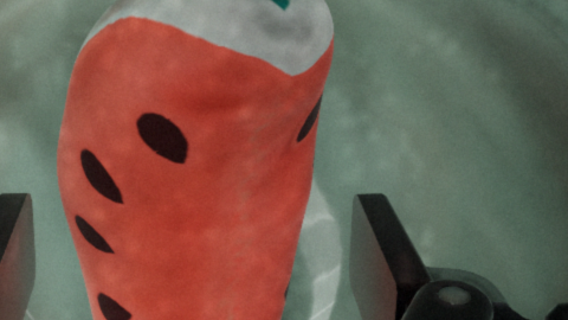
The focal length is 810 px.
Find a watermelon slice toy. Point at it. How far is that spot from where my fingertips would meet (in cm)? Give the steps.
Where the fingertips would meet: at (191, 216), depth ≈ 18.0 cm
Watermelon slice toy: at (163, 234), depth ≈ 14.7 cm
Forward = object depth - fingertip depth = 14.7 - 18.0 = -3.3 cm
Right of the fingertips ≈ -0.5 cm
Down from the fingertips ≈ -0.3 cm
Total distance = sqrt(forward^2 + right^2 + down^2) = sqrt((-3.3)^2 + (-0.5)^2 + (-0.3)^2) = 3.4 cm
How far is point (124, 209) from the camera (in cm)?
14.5
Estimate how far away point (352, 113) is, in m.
0.191
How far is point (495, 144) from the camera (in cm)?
16.0
